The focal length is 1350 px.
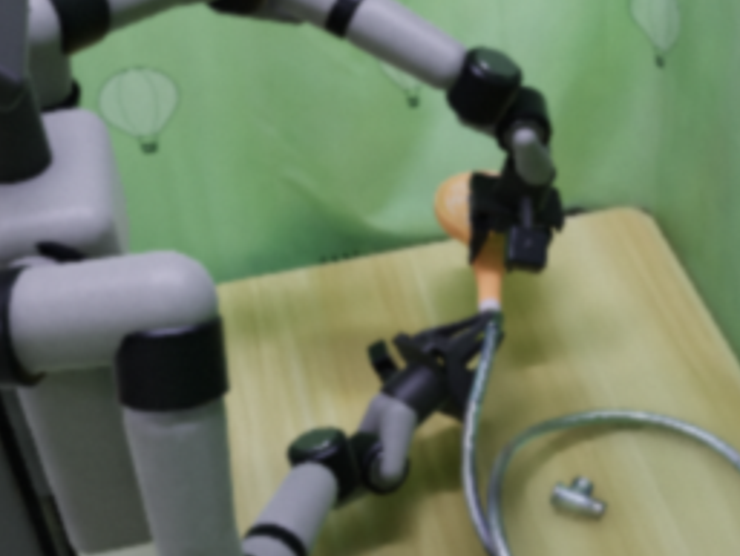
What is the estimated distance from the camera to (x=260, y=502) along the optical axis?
147.9cm

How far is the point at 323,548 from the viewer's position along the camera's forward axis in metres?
1.420

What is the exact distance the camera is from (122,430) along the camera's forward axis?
1229 mm

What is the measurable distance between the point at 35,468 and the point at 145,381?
32.7cm

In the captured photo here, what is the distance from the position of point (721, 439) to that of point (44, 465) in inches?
28.17

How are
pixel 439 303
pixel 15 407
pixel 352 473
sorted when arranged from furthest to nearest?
pixel 439 303, pixel 352 473, pixel 15 407

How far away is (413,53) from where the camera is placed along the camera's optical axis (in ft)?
4.479

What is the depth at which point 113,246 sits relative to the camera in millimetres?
1101

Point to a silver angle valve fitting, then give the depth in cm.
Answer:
[577,499], 141.1 cm

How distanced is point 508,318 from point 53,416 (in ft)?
2.185

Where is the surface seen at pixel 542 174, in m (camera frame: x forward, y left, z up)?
(1.423, -0.180, 0.108)

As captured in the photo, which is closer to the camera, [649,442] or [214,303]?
[214,303]

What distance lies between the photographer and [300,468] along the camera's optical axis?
1.315 meters

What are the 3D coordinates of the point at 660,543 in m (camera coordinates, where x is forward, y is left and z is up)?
(1.386, -0.294, -0.269)

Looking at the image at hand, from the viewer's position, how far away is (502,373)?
1.604 metres

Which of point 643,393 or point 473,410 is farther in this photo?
point 643,393

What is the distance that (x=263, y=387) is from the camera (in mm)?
1624

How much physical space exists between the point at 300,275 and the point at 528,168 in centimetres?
46.8
